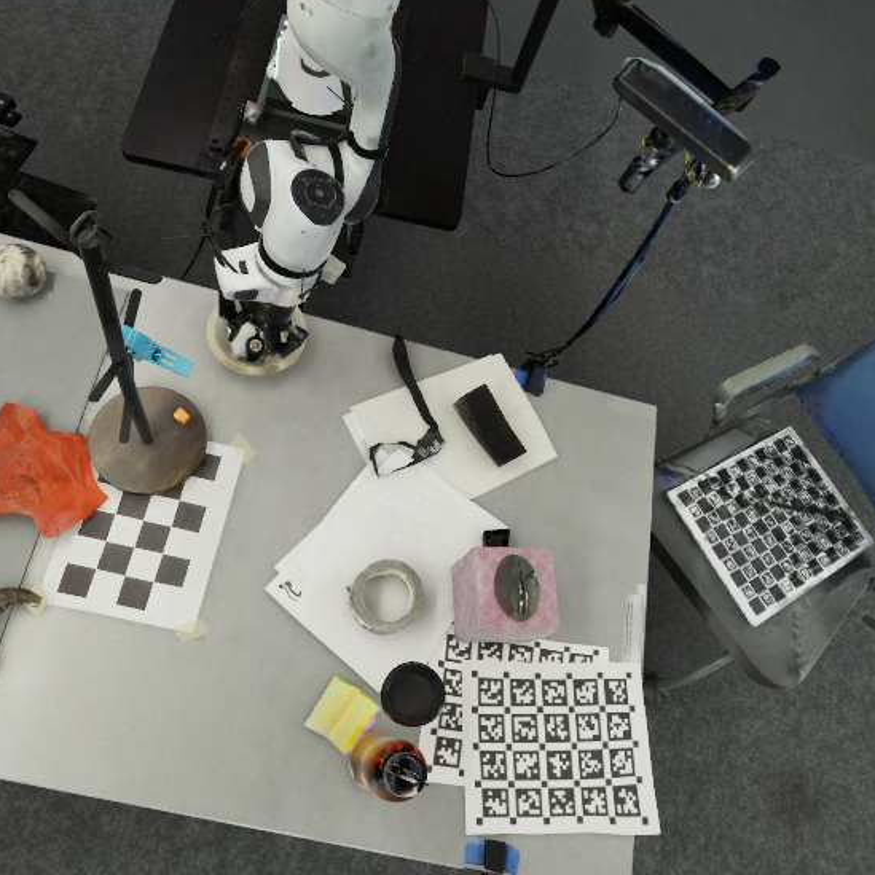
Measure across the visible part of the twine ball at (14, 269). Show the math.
Actual size: about 8.1 cm
Edges: (14, 243), (14, 297)
Size in the image = 297 - 243 = 54 px
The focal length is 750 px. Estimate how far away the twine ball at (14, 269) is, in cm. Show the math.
Depth = focal length * actual size / size in the image = 750 * 8.1 / 54 = 112.5 cm
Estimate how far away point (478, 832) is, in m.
1.008
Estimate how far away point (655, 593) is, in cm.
197.7
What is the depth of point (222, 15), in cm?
140.7
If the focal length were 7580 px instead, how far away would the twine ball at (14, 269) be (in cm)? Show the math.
Depth = focal length * actual size / size in the image = 7580 * 8.1 / 54 = 1137.0 cm
